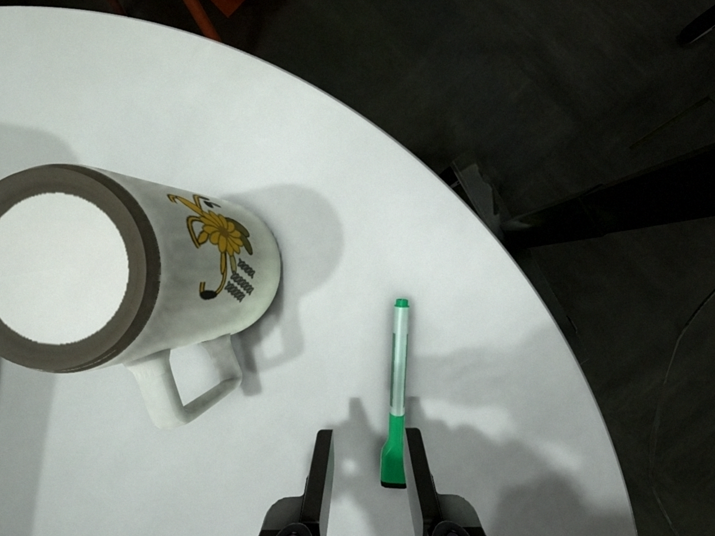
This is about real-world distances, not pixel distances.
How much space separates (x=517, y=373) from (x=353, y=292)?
0.407ft

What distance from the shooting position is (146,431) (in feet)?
0.596

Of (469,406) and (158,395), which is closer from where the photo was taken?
(158,395)

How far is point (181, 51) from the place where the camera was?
0.589ft

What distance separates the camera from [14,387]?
18.7 cm

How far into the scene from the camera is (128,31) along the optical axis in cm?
18.1

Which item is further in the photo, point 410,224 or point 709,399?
point 709,399

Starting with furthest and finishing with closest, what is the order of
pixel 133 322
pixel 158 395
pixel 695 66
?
pixel 695 66, pixel 158 395, pixel 133 322

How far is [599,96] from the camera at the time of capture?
86.3 cm

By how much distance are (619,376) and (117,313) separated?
1.330 meters

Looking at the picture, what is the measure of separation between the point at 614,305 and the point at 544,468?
1052mm

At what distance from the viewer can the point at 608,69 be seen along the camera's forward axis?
33.90 inches

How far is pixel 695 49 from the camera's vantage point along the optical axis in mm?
843

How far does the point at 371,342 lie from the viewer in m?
0.173

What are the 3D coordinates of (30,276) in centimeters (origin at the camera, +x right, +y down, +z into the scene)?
(-11.3, 0.3, 9.0)

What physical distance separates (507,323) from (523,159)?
965 mm

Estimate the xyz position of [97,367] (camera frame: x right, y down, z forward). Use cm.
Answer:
(-9.1, 3.5, 9.1)
